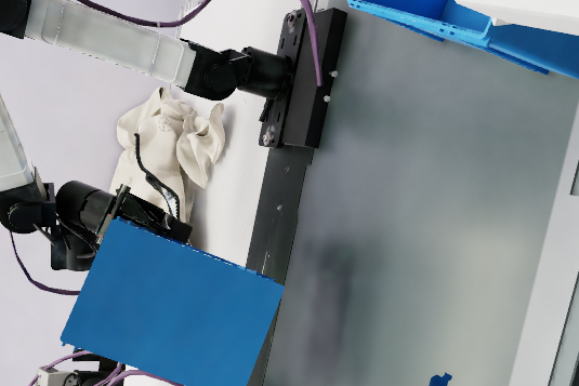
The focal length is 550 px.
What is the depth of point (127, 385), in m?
1.448
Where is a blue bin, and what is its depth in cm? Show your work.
Position in the image: (159, 292)
Endpoints: (85, 279), (260, 349)
Size in pixels = √((260 - 85)² + (349 - 279)²) = 188 px
Actual size ≈ 19.1 cm
Depth = focal length × actual size / size in pixels = 550 × 19.1 / 188 = 55.9 cm
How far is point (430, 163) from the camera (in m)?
0.540
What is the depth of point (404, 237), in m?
0.559
